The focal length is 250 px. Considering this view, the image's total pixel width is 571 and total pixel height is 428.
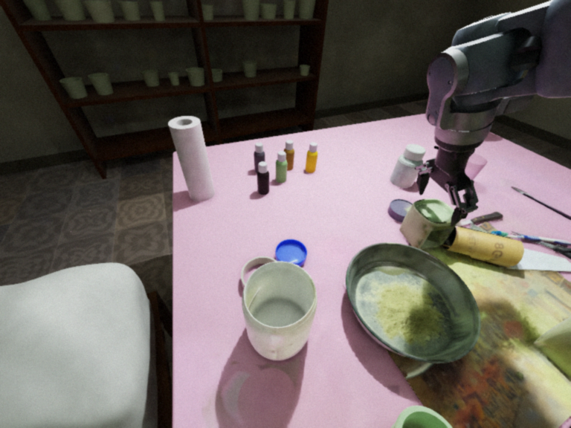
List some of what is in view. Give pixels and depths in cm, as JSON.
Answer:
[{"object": "green paint bottle", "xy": [279, 179], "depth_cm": 72.9}, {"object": "yellow sandpaper roll", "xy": [473, 247], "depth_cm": 53.0}, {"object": "pale green container", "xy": [425, 224], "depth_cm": 52.2}, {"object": "grey metal bowl", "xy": [392, 290], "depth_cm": 48.6}, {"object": "white cylindrical container", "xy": [273, 313], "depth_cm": 44.9}]

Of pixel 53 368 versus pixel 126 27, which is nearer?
pixel 53 368

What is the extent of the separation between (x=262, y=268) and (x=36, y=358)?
381mm

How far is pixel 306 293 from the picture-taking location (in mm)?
407

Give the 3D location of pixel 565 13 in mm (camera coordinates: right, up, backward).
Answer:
(264, 189, -232)

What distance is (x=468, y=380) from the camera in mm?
386

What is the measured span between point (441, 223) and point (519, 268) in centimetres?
21.8

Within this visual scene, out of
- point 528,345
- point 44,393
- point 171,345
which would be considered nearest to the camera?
point 44,393

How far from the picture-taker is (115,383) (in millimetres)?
422

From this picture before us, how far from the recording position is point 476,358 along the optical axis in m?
0.41

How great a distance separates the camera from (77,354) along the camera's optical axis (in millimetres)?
405

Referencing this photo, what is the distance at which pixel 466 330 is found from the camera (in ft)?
1.35

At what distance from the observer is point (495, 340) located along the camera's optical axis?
0.43 meters

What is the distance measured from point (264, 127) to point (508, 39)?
6.788 feet

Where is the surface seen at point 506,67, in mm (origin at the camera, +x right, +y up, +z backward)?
(261, 173, -290)

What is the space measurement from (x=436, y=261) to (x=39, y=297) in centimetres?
72.9

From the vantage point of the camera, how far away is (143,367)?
0.48 metres

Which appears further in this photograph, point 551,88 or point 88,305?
point 88,305
